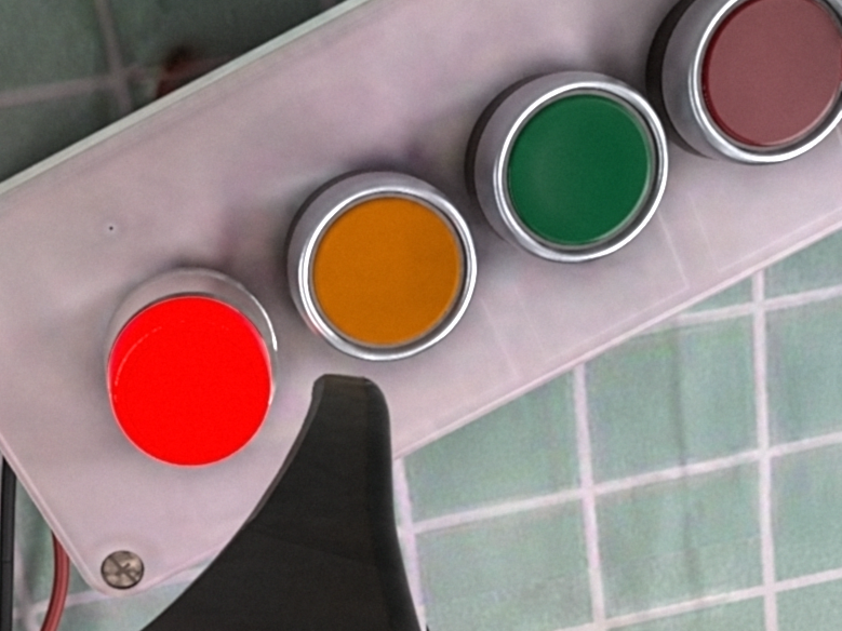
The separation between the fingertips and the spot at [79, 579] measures 15.7 cm.
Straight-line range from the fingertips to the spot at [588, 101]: 5.4 cm.
